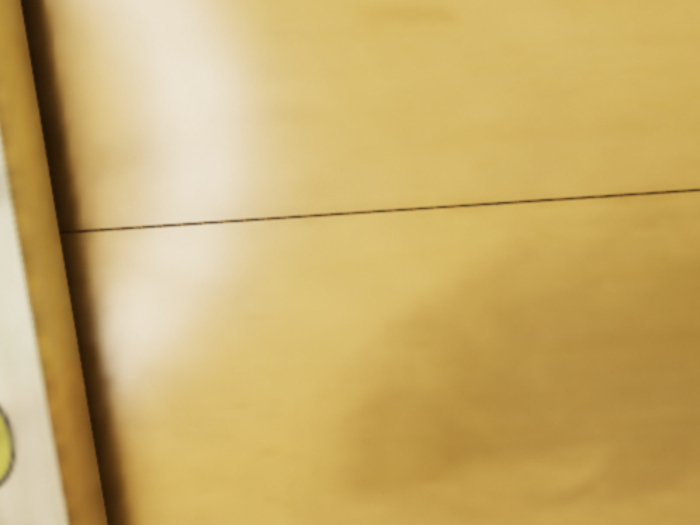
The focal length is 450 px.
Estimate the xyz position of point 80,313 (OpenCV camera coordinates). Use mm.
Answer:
(-60, 13, 104)

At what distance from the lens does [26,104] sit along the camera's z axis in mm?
98

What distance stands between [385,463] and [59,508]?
7.0 centimetres

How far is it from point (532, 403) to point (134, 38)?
118mm

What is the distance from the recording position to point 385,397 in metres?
0.102

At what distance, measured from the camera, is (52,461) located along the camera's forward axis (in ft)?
0.300

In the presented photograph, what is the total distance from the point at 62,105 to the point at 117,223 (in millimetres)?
27

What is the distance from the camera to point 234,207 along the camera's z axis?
0.102 m

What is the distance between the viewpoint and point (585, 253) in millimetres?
99

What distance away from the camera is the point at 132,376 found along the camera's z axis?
104 mm

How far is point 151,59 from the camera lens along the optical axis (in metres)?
0.101

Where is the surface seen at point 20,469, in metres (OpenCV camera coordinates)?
(-0.067, 0.044, 0.092)

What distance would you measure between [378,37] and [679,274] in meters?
0.083

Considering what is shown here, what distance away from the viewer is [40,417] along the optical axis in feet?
0.299

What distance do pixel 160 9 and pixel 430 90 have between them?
59 mm

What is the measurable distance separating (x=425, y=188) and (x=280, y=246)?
0.112 ft

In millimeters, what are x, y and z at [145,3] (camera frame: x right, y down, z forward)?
(-42, -53, 101)

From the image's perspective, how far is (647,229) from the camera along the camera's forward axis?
0.324 feet
